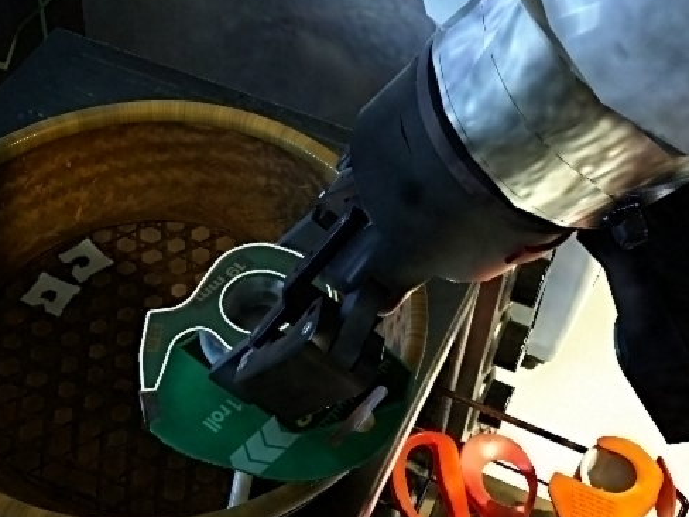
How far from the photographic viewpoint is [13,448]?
584 millimetres

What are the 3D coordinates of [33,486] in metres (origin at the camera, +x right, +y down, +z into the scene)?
(-0.137, 0.100, 0.571)

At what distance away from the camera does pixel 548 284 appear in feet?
2.898

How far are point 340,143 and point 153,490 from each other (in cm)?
24.9

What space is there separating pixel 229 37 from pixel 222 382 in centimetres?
41.7

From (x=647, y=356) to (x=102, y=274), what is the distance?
339 mm

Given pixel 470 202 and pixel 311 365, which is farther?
pixel 311 365

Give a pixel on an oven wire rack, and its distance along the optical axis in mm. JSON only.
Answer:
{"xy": [487, 408], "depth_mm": 745}

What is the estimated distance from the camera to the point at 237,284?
53.2 centimetres

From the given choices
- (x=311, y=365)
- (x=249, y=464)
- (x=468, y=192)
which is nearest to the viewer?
(x=468, y=192)

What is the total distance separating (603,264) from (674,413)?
5.0 centimetres

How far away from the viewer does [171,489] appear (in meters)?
0.577

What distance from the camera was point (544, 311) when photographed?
2.962 feet

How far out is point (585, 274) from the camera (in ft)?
2.825

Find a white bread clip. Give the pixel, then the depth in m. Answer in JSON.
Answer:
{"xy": [86, 246], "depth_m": 0.665}

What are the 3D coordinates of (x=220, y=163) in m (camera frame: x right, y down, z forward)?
(-0.064, -0.049, 0.678)

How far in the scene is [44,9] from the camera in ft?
3.388

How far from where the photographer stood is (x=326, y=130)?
74.7cm
